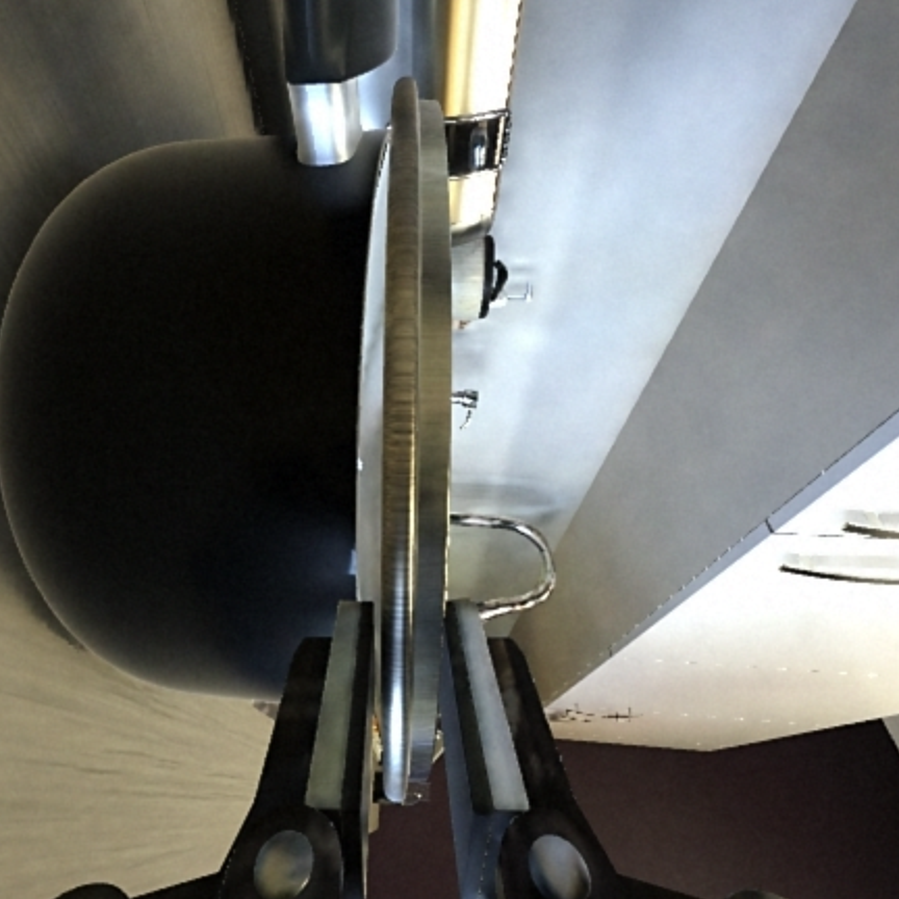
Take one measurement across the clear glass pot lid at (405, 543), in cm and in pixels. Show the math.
True size ≈ 15.5 cm
Edge pixels: (405, 77), (405, 799)
Size in pixels = 799 - 77 = 722 px
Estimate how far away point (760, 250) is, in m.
0.497
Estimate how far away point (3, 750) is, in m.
0.129
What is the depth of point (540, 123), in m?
0.480
